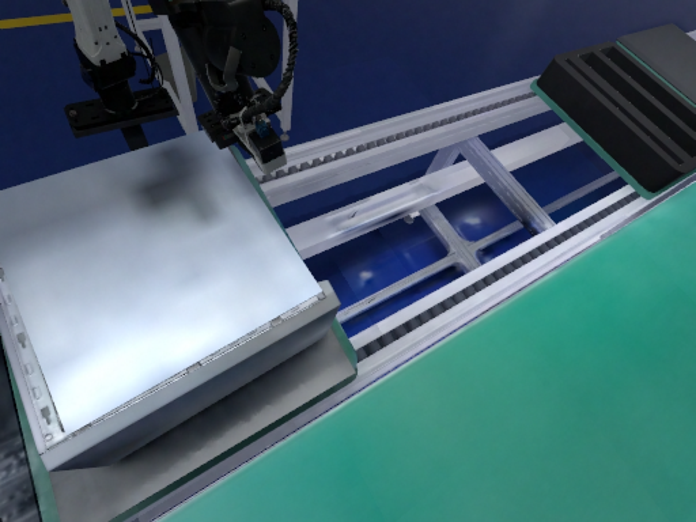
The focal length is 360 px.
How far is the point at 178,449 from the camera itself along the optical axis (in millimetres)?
530

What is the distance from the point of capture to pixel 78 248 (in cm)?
47.7

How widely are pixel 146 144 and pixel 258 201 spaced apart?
48.7 centimetres

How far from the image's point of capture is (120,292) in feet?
1.512

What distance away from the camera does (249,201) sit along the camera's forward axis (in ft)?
1.841

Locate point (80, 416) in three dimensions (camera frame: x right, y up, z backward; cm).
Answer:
(-29.3, -17.1, -39.2)

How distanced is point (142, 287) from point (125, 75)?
472 mm

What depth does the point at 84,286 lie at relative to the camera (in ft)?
1.497

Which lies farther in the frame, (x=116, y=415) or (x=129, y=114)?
(x=129, y=114)

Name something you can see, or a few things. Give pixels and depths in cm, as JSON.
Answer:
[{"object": "grey case side panel", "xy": [94, 286], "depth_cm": 45.9}, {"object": "silver computer case", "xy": [207, 390], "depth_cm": 47.2}]

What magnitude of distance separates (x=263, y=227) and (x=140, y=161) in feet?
0.727

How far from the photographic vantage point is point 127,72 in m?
0.682

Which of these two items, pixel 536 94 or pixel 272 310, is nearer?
pixel 272 310

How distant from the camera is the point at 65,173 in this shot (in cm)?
52.5

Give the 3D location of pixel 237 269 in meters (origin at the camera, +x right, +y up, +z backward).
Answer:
(-0.156, -0.012, -0.505)

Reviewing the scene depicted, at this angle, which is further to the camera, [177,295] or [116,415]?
[177,295]

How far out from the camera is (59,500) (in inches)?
18.98

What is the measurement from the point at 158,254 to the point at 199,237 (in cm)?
5.8
